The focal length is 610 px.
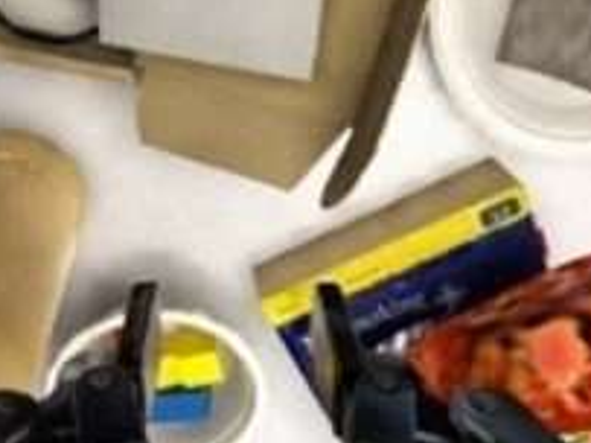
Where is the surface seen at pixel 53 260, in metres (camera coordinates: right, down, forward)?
(-0.125, 0.020, 0.298)

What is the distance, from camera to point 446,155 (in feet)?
1.466

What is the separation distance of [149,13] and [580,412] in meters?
0.326

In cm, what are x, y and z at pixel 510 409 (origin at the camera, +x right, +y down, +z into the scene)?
(3.9, 3.6, 12.3)

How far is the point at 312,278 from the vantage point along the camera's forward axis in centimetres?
41.8

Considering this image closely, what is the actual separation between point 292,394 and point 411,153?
0.224 metres

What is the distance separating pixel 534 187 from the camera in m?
0.472

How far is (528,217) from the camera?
427 millimetres

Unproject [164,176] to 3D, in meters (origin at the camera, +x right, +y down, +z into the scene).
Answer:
(-0.094, -0.031, 0.412)

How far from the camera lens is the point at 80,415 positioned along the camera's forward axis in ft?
0.361

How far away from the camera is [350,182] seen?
30.9 centimetres

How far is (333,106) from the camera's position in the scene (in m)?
0.328

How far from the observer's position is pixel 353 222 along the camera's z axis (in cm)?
45.2

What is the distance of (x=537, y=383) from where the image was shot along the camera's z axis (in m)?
0.369

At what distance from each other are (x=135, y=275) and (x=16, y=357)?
0.214m
